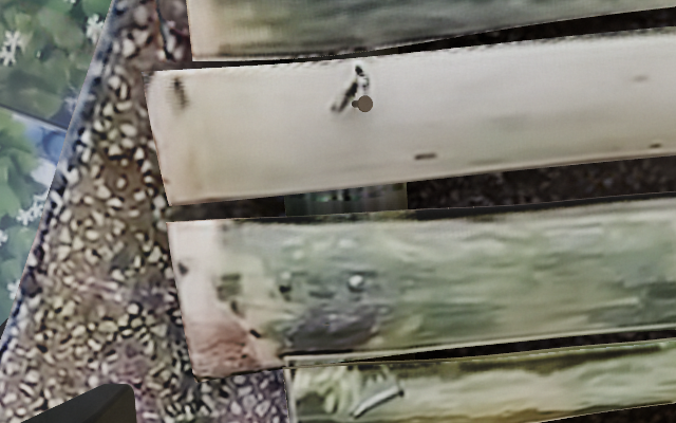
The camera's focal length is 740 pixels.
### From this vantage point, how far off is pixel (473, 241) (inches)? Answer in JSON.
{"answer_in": 7.9}

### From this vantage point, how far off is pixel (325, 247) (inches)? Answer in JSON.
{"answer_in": 7.7}

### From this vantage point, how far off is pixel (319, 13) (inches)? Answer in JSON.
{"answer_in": 7.4}

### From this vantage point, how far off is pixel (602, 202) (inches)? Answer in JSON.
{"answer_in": 8.1}

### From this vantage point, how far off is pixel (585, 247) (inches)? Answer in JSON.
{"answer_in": 8.0}

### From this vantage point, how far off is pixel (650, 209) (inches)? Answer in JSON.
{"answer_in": 8.1}

